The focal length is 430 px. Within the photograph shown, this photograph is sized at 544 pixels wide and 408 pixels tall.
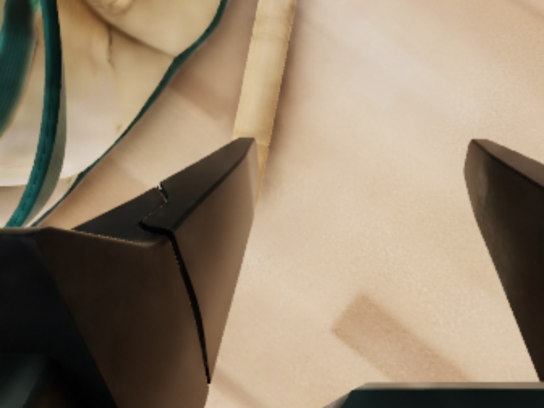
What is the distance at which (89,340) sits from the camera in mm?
48

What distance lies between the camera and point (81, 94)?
0.146 m

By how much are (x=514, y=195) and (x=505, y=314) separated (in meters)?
0.114

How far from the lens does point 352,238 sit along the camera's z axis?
7.37 inches

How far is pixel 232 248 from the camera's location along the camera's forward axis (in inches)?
3.56

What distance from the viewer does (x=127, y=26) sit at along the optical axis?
0.150m

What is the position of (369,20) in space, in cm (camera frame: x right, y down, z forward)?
(4.5, -8.3, 18.3)

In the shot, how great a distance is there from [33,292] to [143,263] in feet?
0.049

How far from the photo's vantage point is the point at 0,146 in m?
0.130

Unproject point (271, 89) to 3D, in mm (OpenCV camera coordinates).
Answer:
(1, -49, 182)

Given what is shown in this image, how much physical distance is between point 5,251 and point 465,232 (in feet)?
0.561

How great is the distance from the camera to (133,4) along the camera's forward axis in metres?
0.138

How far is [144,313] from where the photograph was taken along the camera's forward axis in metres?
0.058

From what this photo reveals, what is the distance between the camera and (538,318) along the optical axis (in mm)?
76

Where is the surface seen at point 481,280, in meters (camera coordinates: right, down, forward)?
(0.090, 0.033, 0.173)
